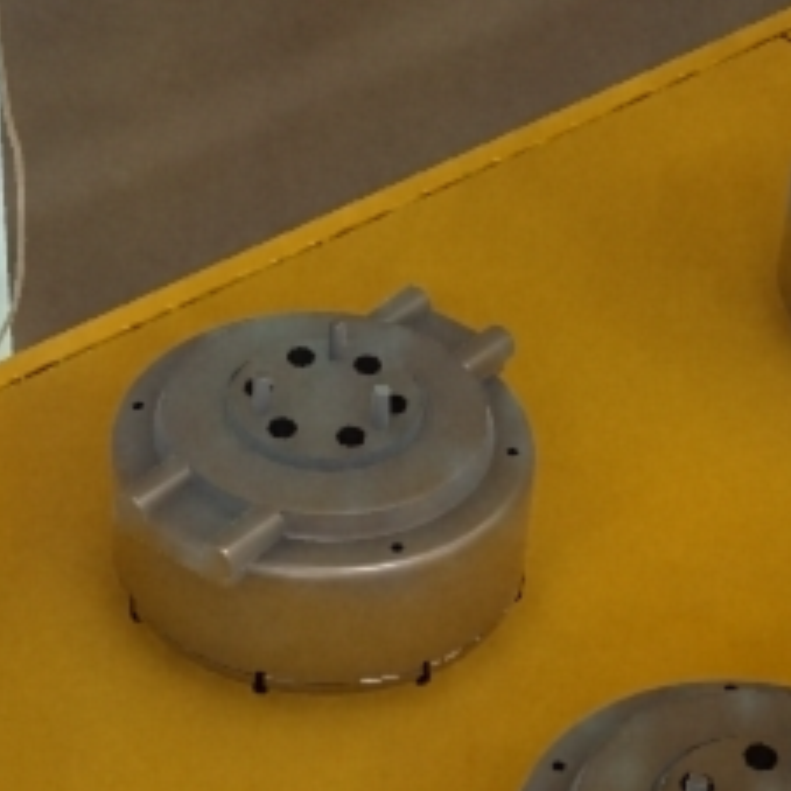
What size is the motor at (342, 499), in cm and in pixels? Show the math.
Physical size ≈ 9.4 cm
Opposite edges: (112, 545), (534, 461)
Size in the image = √((534 − 112)² + (545 − 461)²) = 430 px
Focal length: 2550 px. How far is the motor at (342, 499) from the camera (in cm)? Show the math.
Depth = focal length × physical size / size in the image = 2550 × 9.4 / 430 = 55.7 cm
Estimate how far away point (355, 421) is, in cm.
55.5
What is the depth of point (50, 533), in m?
0.592
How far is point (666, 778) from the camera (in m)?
0.472
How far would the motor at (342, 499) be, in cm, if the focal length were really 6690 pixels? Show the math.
Depth = focal length × physical size / size in the image = 6690 × 9.4 / 430 = 146.2 cm
